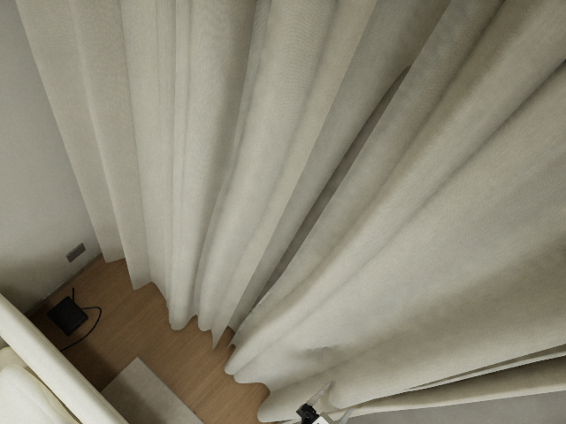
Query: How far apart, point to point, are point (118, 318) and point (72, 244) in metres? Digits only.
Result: 0.45
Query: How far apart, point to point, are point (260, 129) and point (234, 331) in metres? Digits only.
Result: 1.78
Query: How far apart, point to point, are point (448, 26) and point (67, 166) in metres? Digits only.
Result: 1.48
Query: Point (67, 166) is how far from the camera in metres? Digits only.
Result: 1.71
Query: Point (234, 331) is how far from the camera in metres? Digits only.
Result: 2.45
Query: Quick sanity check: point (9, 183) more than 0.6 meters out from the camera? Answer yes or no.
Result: Yes.
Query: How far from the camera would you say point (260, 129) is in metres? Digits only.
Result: 0.83
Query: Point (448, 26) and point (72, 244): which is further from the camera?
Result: point (72, 244)
